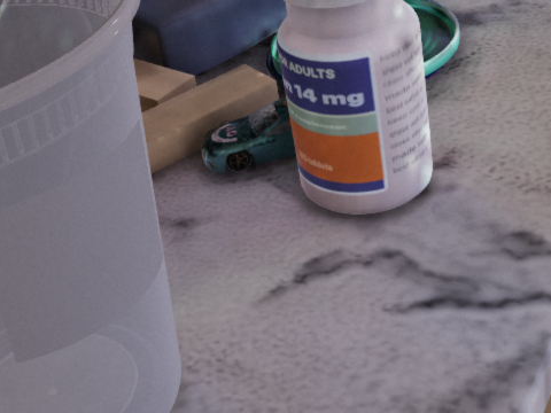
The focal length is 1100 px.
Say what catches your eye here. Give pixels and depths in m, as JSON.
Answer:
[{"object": "white bottle", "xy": [356, 78], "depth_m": 0.385}]

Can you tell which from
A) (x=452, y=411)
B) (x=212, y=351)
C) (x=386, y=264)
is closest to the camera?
(x=452, y=411)

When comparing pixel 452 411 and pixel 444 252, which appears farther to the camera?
pixel 444 252

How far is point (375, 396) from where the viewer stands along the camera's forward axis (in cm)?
34.3

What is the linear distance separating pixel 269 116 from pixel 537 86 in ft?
0.393

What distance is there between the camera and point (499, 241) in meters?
0.396

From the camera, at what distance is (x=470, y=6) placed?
553mm

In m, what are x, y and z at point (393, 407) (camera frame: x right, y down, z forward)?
(0.036, 0.062, 0.338)

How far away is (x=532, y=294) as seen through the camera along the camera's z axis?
14.60 inches

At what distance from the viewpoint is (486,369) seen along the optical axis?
13.60 inches

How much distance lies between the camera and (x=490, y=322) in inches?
14.27

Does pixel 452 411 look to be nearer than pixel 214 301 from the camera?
Yes

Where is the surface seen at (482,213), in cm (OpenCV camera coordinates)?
(7.7, 0.3, 41.1)

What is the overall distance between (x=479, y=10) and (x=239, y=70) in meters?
0.131

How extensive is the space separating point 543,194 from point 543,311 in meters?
0.066

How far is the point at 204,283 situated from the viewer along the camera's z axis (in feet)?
1.320

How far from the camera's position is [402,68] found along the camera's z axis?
1.279ft

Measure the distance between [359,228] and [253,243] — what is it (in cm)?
4.1
